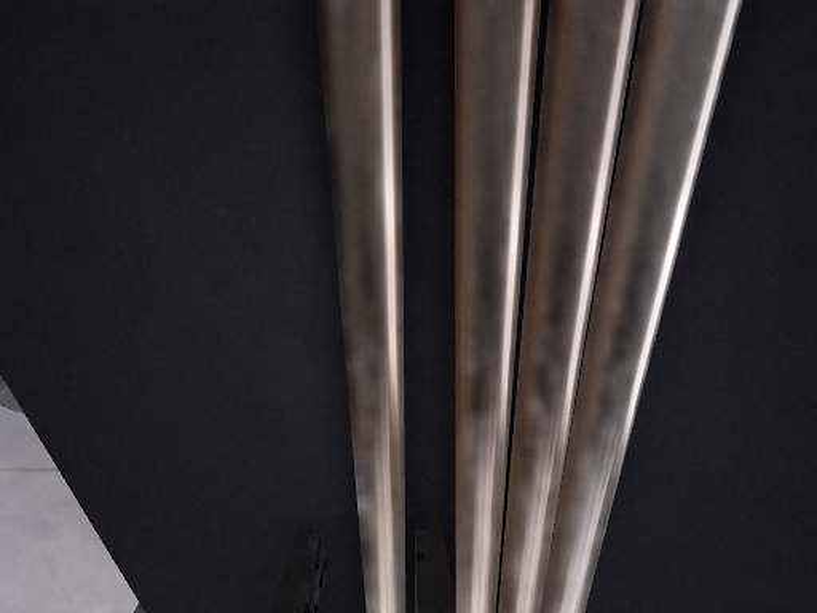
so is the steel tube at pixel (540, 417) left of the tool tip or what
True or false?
False.
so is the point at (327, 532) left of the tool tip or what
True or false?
True.
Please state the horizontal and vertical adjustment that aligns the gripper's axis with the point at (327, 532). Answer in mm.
To center the point at (327, 532) on the tool axis, the gripper moves 17 mm to the left and 21 mm down.
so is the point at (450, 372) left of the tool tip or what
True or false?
False.
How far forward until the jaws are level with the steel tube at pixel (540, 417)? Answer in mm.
The along-axis distance from the fingertips to the steel tube at pixel (540, 417) works out to 6 mm.
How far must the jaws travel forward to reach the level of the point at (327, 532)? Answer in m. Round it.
The forward offset of the point at (327, 532) from the gripper's fingertips along the gripper's pointing direction is 0.02 m.
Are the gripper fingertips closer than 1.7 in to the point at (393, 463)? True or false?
True.
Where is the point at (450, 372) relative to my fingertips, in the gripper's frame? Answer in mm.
The hand-frame displacement from the fingertips to the point at (450, 372) is 21 mm to the right, 44 mm up and 19 mm forward.
